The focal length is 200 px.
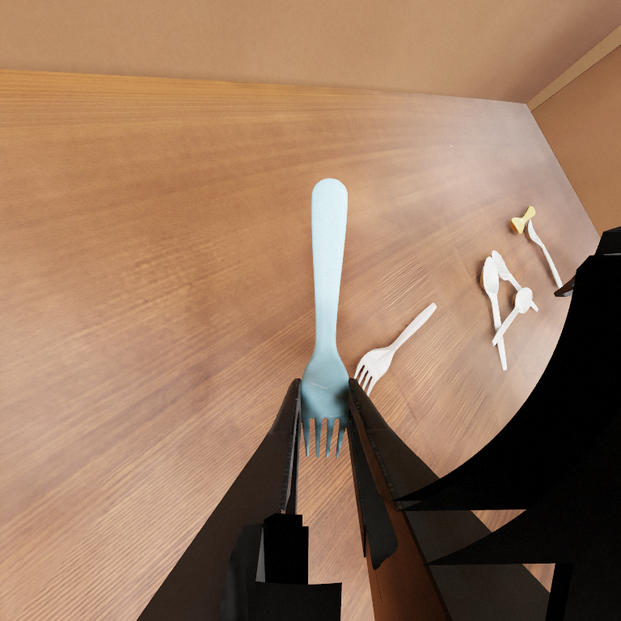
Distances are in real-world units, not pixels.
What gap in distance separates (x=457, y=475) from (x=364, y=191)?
0.29 m

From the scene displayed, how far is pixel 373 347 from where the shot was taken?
0.21m

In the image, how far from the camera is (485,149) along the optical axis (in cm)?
43.1

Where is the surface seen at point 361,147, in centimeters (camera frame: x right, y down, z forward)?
(6.8, -21.7, 26.8)

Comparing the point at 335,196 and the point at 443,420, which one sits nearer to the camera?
the point at 335,196

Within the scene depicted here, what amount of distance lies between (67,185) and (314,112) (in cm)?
25.6

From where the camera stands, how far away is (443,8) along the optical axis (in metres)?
0.25

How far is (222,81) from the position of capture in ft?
0.67

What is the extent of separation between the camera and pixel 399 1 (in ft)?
0.72

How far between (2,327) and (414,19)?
0.49m

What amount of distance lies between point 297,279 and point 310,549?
0.21m

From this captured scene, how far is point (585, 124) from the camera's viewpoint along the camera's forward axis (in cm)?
58.2

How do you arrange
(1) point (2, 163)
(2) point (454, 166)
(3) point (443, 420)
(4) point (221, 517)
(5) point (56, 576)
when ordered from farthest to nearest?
(2) point (454, 166), (3) point (443, 420), (1) point (2, 163), (5) point (56, 576), (4) point (221, 517)

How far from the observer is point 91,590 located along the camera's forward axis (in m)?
0.10

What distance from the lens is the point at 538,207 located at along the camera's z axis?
48.5cm

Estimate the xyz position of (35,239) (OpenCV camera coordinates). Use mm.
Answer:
(-169, -44, 124)

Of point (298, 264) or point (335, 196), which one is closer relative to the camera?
point (335, 196)
